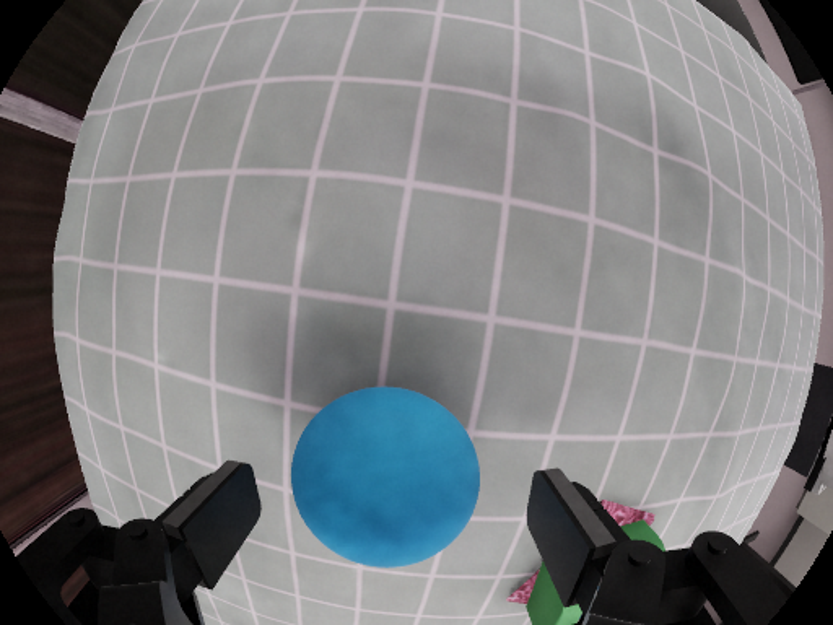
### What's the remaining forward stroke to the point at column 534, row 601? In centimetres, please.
3 cm.

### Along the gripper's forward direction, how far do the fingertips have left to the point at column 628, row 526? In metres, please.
0.03 m.

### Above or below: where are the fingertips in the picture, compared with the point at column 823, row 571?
Above.

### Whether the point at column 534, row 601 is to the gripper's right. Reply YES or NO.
YES.

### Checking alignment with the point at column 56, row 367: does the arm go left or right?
Left.

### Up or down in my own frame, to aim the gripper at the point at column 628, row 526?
Down.

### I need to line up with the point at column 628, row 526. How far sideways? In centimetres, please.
13 cm to the right.

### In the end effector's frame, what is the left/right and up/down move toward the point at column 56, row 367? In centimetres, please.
42 cm to the left; 2 cm down.

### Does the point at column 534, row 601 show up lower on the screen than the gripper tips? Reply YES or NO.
YES.

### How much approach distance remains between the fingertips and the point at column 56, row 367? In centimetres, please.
12 cm.

